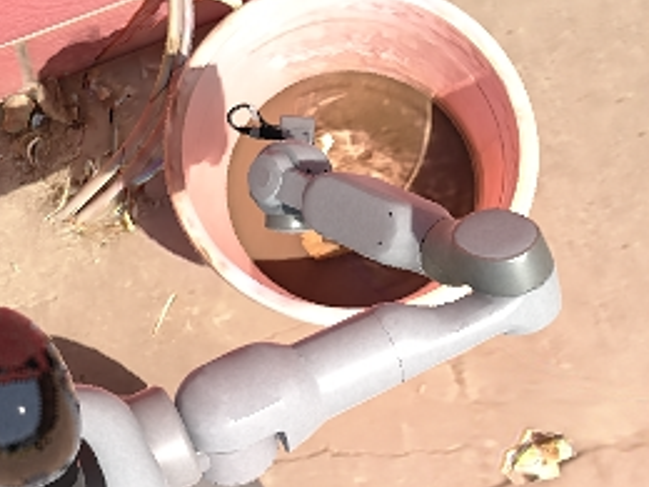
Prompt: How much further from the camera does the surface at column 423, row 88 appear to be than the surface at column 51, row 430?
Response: 128 centimetres.

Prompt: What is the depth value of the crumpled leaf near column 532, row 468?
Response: 392 centimetres.

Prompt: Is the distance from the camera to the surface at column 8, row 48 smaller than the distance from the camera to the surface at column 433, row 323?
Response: No.

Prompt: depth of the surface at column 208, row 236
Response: 382 centimetres.

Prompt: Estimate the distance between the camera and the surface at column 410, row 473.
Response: 393 centimetres.

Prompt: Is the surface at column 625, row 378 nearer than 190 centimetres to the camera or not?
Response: No.

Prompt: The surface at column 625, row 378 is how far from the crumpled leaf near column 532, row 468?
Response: 18 centimetres.

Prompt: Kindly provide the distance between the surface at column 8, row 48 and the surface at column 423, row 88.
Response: 56 centimetres.

